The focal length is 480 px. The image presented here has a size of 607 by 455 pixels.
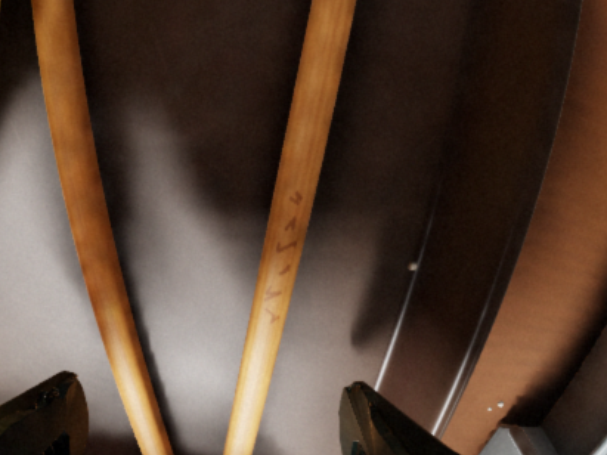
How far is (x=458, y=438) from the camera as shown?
0.133 meters

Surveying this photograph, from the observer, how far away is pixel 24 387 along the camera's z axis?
0.345ft

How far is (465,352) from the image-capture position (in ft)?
0.309

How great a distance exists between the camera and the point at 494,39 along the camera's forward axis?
0.080 metres

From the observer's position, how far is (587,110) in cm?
9.6

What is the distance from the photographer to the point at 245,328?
0.103 metres

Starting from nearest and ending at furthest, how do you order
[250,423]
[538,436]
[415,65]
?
[415,65]
[250,423]
[538,436]

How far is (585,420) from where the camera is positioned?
116mm

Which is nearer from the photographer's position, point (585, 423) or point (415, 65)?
point (415, 65)

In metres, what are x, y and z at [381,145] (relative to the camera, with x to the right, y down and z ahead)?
(0.015, -0.016, 0.090)

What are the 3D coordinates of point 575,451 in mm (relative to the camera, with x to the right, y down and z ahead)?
(82, 66, 116)

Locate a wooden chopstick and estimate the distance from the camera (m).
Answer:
(58, 37), 0.069 m

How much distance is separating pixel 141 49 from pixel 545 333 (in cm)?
12.3

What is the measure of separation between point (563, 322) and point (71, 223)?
12.6 cm

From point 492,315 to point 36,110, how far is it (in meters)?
0.099

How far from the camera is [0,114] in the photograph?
0.259 feet

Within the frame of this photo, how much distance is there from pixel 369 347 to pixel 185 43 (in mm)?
77

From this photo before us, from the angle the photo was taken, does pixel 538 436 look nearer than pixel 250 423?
No
